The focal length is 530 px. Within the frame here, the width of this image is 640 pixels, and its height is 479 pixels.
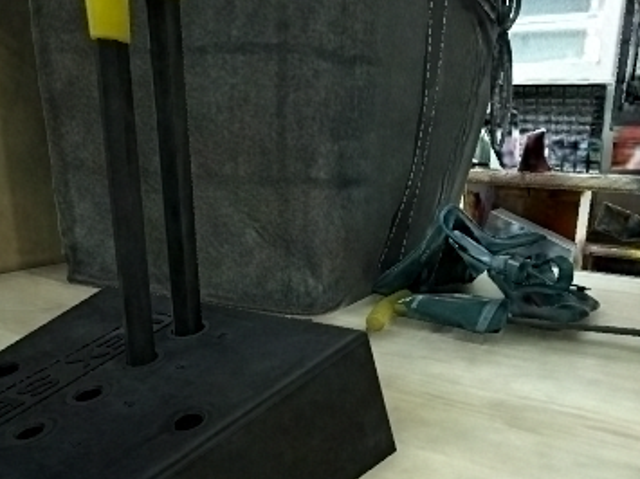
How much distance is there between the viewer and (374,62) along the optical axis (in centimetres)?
37.1

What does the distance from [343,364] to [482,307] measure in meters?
0.17

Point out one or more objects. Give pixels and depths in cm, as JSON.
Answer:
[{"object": "crumpled dark teal fabric", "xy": [433, 256], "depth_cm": 36.4}]

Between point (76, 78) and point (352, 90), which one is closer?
point (352, 90)

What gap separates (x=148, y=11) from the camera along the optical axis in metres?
0.18

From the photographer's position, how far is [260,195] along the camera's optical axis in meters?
0.37

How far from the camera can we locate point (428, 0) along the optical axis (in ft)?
1.33

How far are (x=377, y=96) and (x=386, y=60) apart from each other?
0.082 ft

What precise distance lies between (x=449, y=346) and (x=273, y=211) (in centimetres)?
14.9

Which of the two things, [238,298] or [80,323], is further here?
[238,298]

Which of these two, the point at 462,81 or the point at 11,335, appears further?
the point at 462,81

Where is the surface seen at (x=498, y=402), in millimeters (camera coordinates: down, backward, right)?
(78, -235, 85)

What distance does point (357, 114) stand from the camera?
368mm

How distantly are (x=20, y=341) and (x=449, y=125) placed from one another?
364mm

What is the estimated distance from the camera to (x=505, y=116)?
0.52m

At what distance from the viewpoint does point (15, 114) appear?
48.0 cm

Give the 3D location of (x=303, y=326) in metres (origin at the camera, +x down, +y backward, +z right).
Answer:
(0.033, -0.200, -0.005)

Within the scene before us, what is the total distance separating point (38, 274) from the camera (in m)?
0.48
